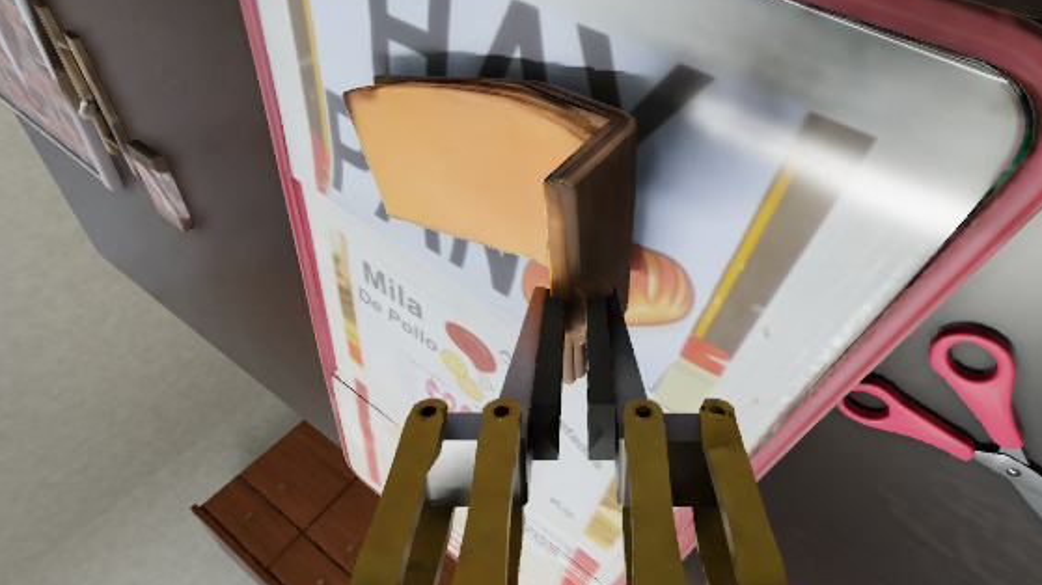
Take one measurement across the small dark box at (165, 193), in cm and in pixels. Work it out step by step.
Actual size ≈ 11.9 cm
Edge pixels: (140, 141), (183, 230)
Size in pixels = sqrt((183 - 140)^2 + (230 - 141)^2) = 99 px
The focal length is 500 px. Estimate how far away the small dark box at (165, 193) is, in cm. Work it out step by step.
Distance = focal length * actual size / size in pixels = 500 * 11.9 / 99 = 60.1 cm
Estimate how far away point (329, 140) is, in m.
0.381
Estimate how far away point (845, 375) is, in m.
0.239
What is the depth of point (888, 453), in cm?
27.4
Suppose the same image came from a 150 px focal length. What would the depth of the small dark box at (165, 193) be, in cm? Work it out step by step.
Distance = focal length * actual size / size in pixels = 150 * 11.9 / 99 = 18.0 cm
